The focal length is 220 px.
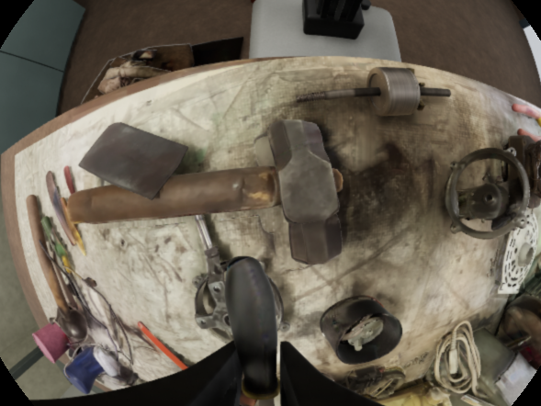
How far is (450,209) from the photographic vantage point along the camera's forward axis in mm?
153

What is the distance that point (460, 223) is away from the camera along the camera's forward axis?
0.14m

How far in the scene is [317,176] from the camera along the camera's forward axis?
143 mm

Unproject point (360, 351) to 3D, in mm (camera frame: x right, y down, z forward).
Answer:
(99, 164, 184)

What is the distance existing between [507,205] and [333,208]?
17.6 cm

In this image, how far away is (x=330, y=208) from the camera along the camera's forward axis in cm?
14.5

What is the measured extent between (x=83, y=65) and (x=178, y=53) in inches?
31.56

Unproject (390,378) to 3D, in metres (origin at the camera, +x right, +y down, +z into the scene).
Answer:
(0.167, 0.246, 0.196)

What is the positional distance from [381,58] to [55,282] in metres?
0.89

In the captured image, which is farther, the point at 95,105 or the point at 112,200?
the point at 95,105

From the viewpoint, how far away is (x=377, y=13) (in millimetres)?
440

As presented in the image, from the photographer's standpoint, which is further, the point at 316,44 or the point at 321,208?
the point at 316,44

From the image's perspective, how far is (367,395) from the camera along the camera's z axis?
21.7 cm

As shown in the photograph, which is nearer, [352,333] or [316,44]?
[352,333]

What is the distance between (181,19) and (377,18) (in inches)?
31.45

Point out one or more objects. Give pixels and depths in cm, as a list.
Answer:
- metal file (241,276): 5.2 cm
- silver motor rotor (398,87): 12.5 cm
- dark grey sheet (129,164): 16.5 cm
- dark round container (339,314): 17.6 cm
- hammer (309,223): 15.0 cm

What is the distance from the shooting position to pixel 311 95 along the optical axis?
14.8 cm

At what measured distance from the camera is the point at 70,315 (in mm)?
200
